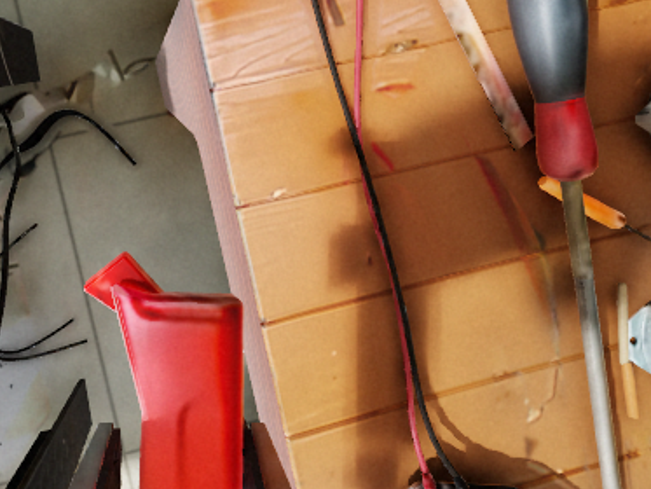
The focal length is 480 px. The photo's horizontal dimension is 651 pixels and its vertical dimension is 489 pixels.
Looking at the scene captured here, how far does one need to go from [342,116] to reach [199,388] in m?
0.16

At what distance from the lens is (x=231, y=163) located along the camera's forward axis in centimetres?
22.3

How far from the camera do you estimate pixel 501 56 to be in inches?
10.19

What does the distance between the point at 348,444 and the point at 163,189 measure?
14.98 inches

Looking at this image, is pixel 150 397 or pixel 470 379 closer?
pixel 150 397

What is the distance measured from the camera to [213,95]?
214 mm

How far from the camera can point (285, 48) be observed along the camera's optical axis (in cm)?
22.1

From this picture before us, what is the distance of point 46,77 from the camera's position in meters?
0.47

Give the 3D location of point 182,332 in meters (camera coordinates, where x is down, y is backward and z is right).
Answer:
(0.021, -0.119, -0.036)

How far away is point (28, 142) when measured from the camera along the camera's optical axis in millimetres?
474

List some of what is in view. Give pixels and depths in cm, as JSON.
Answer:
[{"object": "hacksaw blade", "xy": [498, 98], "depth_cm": 26.0}]

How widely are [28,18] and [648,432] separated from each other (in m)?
0.62

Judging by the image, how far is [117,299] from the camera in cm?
11.2

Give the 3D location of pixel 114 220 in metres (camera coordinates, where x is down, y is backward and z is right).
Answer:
(-0.026, -0.542, -0.256)

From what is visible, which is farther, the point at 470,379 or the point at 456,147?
the point at 470,379

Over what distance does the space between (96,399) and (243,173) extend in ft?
1.61

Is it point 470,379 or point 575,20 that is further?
point 470,379

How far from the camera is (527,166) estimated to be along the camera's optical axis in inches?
10.92
